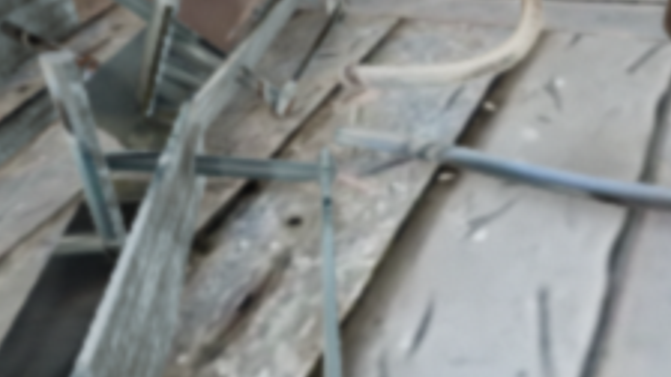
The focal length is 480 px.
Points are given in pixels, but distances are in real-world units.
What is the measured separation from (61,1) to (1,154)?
11.5 cm

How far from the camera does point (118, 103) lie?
0.22 meters

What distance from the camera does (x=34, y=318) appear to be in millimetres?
161

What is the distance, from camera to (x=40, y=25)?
0.33 meters

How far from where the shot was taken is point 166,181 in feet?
0.52

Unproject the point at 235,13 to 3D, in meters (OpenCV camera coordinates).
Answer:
(-0.040, -0.075, 0.252)

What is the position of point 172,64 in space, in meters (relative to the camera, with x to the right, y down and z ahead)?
(-0.068, -0.051, 0.248)

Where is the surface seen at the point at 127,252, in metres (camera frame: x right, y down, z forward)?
(-0.048, 0.018, 0.128)

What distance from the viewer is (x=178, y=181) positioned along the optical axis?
17.3cm

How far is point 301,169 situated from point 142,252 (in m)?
0.08

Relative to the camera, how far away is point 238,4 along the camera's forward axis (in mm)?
253

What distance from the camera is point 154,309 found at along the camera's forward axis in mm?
142

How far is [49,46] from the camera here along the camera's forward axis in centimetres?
30.5

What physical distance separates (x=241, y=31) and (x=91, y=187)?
0.09 m

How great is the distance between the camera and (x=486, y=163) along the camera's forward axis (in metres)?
0.17
